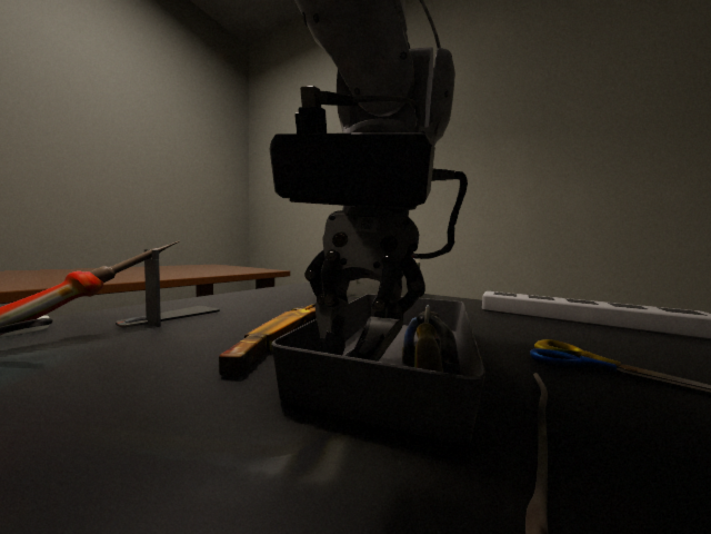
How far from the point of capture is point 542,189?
124.5 centimetres

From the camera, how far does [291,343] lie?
18.5cm

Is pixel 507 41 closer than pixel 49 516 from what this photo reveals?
No

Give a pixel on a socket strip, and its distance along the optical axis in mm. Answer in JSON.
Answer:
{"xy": [697, 323], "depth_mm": 299}

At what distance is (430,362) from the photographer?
0.557ft

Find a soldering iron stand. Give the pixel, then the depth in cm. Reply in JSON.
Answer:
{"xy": [150, 305], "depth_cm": 33.1}

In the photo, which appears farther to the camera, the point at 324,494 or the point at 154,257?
the point at 154,257

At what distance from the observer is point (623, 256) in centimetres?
108.9

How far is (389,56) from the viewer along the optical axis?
0.627 ft

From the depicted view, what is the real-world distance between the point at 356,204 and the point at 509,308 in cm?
41.2

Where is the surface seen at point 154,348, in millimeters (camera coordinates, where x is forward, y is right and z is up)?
(258, -196, -80)

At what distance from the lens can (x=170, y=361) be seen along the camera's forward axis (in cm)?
23.1

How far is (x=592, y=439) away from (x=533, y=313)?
12.03 inches

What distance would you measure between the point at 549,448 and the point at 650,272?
1514 mm

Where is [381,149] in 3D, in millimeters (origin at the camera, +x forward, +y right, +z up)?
(92, 10, 43)

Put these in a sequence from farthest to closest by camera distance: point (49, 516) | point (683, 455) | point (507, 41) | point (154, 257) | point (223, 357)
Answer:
point (507, 41) → point (154, 257) → point (223, 357) → point (683, 455) → point (49, 516)

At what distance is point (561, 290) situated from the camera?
3.999 ft

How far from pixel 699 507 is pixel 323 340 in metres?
0.194

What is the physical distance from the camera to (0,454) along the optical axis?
0.129 meters
